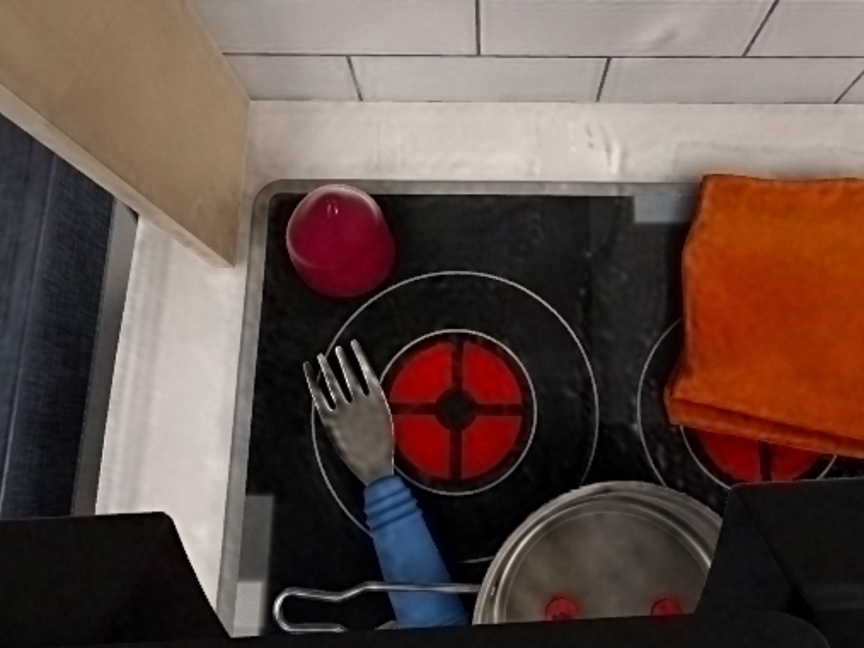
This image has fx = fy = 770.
How far are the gripper fingertips from the blue handled fork at (358, 433)?

About 139 millimetres.

Report the distance the orange folded cloth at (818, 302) lies ahead of the fingertips along the gripper's heading.

About 146 millimetres.

In image terms, is the orange folded cloth left of the end effector? (yes/no)

No.

How far in front of the end effector tip, along its axis, is point (599, 280)?

About 162 millimetres.

Before grasping point (599, 280), what lateral and vertical alignment move is needed?

Right by 51 millimetres; up by 2 millimetres.

